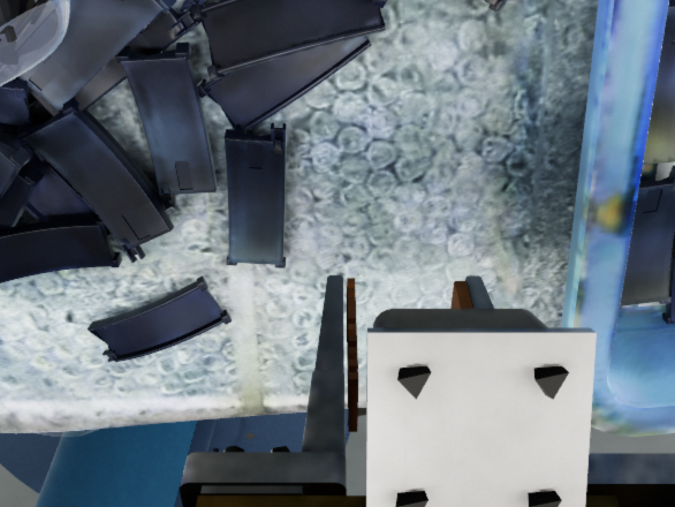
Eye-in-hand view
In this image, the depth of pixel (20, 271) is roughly nine inches.
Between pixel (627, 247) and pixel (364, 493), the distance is fifty-three inches.
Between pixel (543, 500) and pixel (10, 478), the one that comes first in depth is pixel (543, 500).
